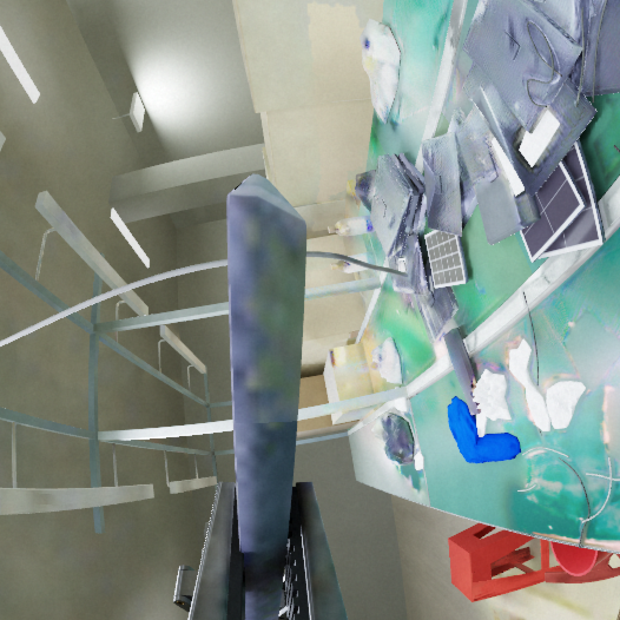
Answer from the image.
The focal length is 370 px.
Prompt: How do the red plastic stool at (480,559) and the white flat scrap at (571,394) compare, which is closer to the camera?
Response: white flat scrap

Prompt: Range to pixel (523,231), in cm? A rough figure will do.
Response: 50

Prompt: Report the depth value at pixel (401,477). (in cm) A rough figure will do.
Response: 154

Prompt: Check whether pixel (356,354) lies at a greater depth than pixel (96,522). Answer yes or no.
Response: Yes.

